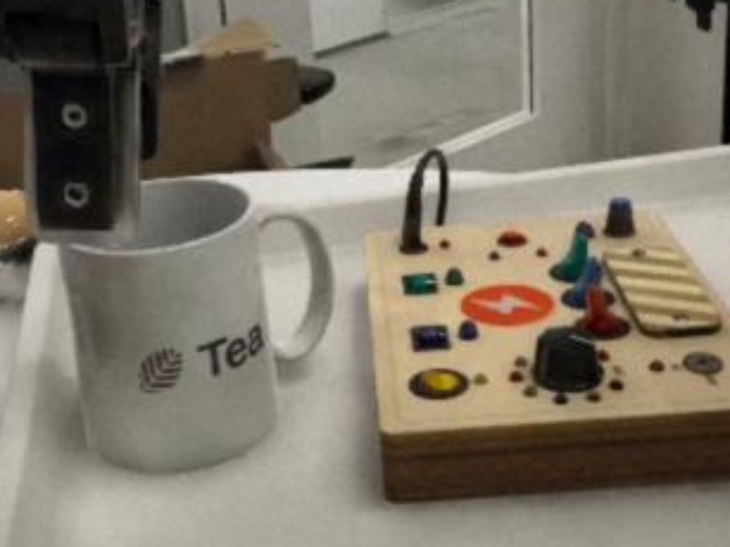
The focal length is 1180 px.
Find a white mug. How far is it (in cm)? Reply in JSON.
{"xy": [191, 353], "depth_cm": 45.0}
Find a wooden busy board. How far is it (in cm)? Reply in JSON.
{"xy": [488, 369], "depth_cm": 46.1}
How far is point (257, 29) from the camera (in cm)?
119.4
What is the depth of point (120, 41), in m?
0.20
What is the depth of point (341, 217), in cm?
66.3
